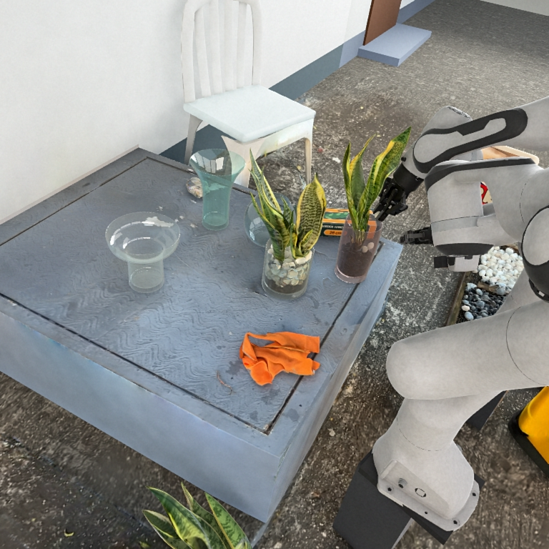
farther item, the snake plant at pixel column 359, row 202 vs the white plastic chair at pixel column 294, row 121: The white plastic chair.
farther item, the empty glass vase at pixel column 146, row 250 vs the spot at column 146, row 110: The spot at column 146, row 110.
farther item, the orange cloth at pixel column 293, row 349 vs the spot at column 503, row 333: The orange cloth at pixel column 293, row 349.
